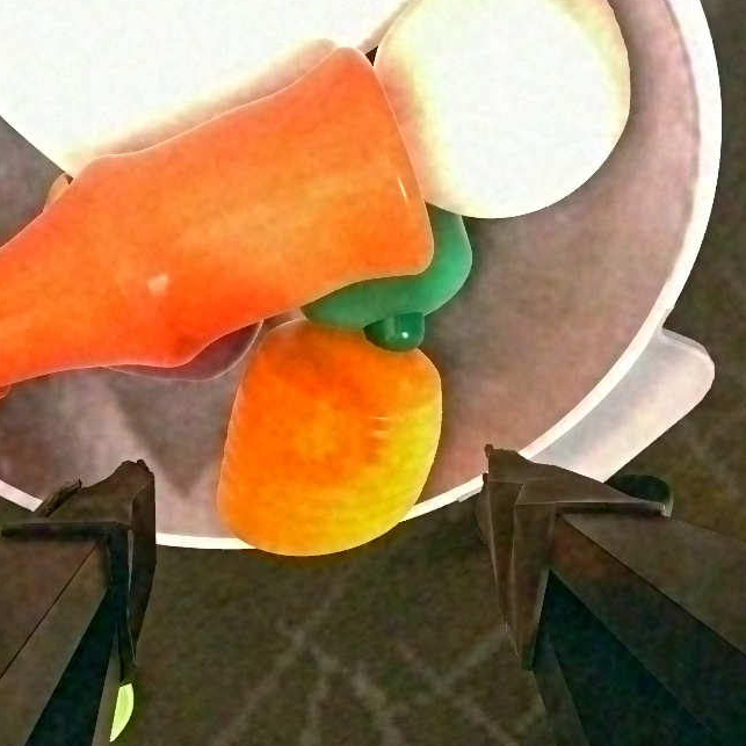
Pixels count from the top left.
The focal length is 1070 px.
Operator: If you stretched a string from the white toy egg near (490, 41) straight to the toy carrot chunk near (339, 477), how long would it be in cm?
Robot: 6.5
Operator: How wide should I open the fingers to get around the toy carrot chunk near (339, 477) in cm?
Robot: 3.4
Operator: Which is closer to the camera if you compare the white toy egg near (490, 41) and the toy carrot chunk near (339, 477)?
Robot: white toy egg
